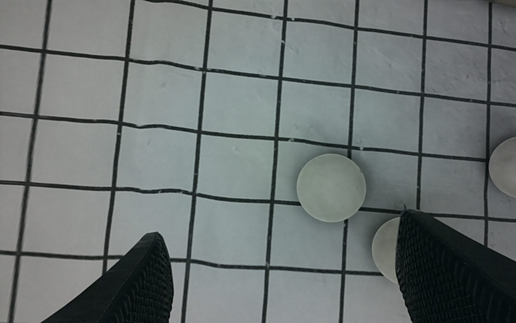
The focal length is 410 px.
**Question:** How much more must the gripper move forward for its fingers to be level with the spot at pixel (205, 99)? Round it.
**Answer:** 6 inches

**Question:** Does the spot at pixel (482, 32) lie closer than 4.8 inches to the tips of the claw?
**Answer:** Nope

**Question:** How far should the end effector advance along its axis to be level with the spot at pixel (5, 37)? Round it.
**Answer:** 6 inches

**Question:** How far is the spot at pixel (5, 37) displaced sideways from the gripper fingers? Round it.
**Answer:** 6 inches left

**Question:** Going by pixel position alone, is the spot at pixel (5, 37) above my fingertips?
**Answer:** Yep

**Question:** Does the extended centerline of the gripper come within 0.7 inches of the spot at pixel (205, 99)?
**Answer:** Nope

